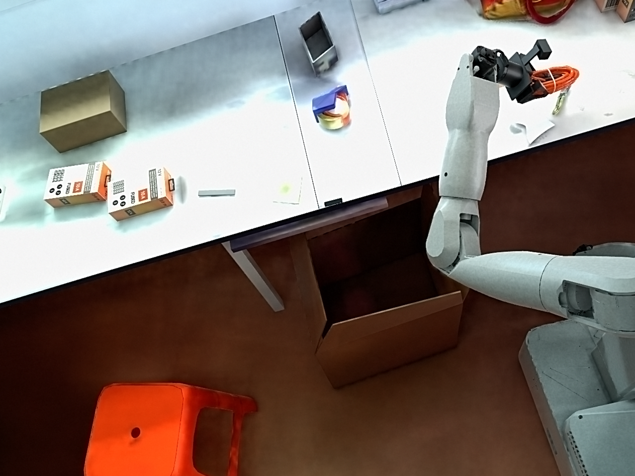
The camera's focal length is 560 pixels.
How far from the camera would you say the spot at pixel (x=278, y=194) is?
approximately 5.0 ft

Please report the distance between the lens and the box at (x=57, y=191).
approximately 5.3 ft

camera to the red plastic stool at (x=173, y=434) distance pls
approximately 5.2 ft

For this image, determine the depth of the small brown carton at (x=98, y=99).
approximately 5.5 ft

How far from the box at (x=57, y=191) is the small brown carton at (x=98, y=99)?
approximately 1.0 ft

